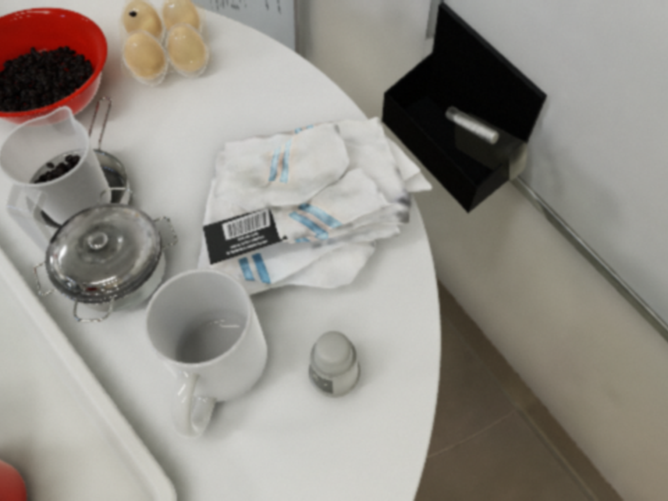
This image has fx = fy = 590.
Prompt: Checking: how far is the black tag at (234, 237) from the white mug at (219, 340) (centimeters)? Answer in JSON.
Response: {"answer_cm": 9.4}

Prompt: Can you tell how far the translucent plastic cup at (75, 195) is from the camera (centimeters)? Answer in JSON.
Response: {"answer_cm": 55.8}

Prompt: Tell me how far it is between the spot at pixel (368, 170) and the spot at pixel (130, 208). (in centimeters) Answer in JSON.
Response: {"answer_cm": 22.9}

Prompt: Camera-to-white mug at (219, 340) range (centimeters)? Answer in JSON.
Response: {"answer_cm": 53.4}

